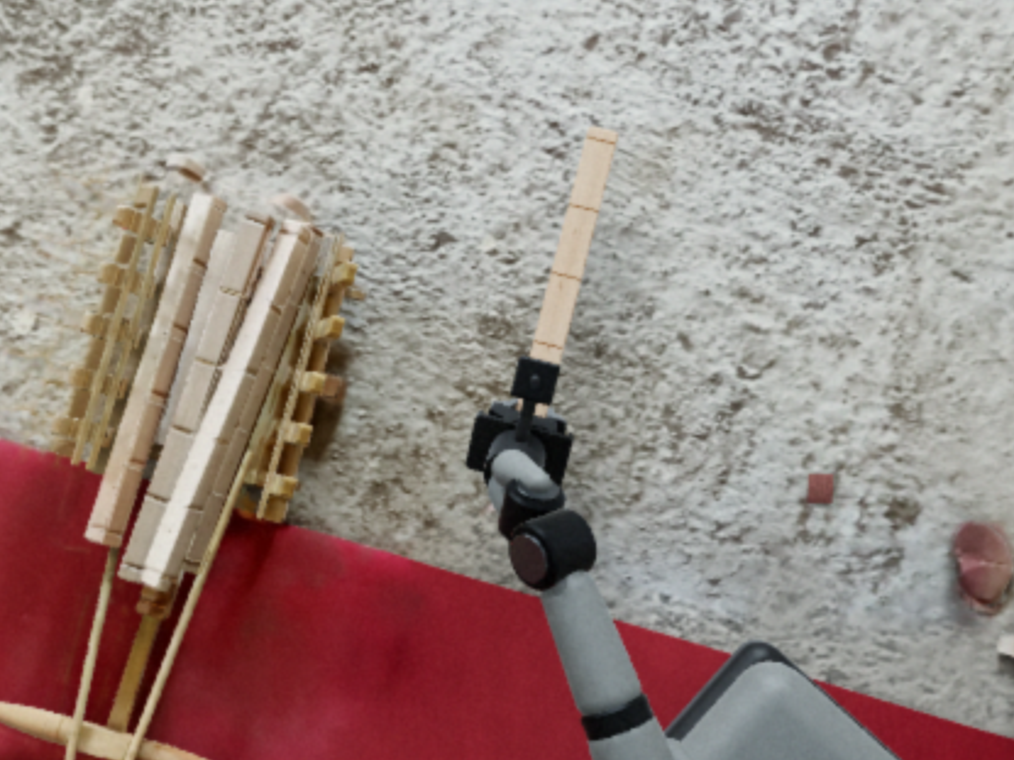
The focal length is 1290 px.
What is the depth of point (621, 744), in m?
1.130
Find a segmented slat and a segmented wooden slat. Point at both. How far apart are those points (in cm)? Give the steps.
Segmented slat: at (179, 533), depth ≈ 137.2 cm
Segmented wooden slat: at (563, 277), depth ≈ 140.3 cm
Difference across the image ≈ 49.6 cm
Depth difference = 140.3 − 137.2 = 3.1 cm
Straight-line distance = √(difference across the image² + depth difference²) = √(49.6² + 3.1²) = 49.7 cm
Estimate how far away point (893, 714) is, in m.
1.407
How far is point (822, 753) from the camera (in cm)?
122.9
